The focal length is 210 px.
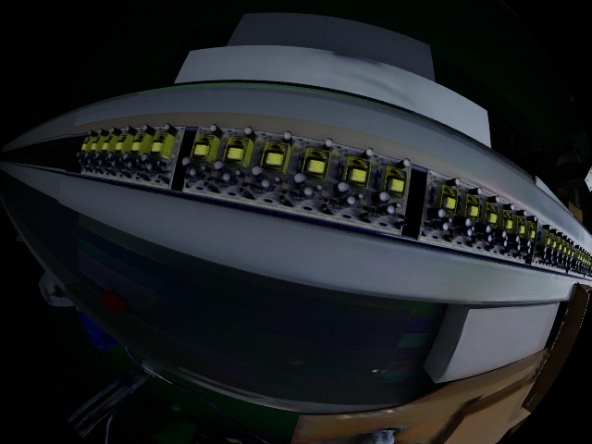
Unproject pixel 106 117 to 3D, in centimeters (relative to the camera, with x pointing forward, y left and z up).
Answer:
(19.2, 28.2, 15.5)

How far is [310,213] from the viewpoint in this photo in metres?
0.180

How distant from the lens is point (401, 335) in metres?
0.234

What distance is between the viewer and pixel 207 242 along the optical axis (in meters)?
0.185

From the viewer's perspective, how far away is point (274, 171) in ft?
0.554

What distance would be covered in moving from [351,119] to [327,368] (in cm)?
30.8

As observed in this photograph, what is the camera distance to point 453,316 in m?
0.209

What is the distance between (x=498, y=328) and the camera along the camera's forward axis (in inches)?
7.06

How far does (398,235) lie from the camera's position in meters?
0.176

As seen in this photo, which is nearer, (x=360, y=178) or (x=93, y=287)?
(x=360, y=178)

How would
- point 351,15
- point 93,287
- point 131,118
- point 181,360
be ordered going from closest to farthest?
point 131,118
point 181,360
point 93,287
point 351,15

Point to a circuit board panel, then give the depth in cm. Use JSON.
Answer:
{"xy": [473, 223], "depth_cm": 17.0}

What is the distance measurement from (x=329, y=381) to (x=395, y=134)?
328 mm

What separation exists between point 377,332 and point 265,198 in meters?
0.222

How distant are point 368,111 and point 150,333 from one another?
421 mm

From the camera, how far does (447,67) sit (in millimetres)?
883

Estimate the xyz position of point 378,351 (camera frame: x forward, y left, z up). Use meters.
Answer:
(0.236, -0.115, -0.181)

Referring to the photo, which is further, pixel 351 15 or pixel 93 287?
pixel 351 15
